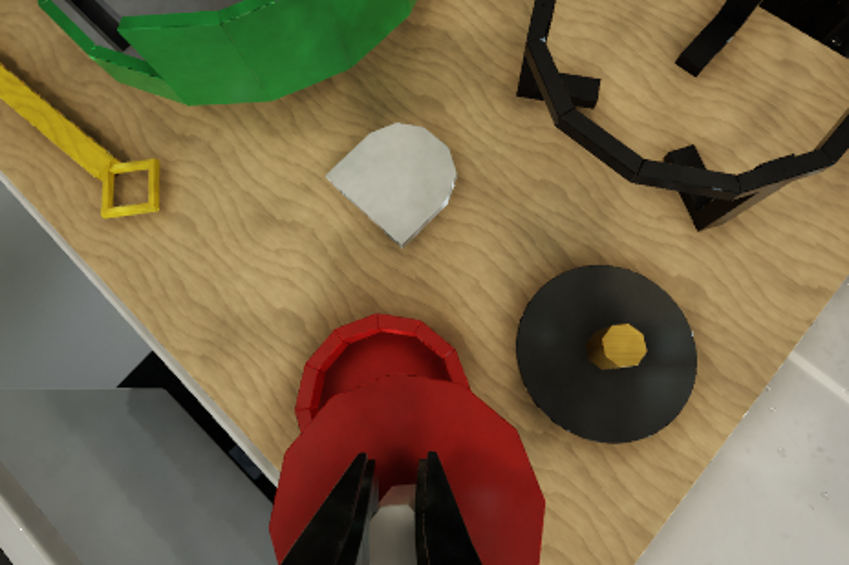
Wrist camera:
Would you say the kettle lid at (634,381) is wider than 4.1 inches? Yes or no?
No.
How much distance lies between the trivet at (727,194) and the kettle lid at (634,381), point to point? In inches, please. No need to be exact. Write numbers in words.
Three inches.
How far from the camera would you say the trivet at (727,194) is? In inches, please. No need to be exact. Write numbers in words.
Six inches.
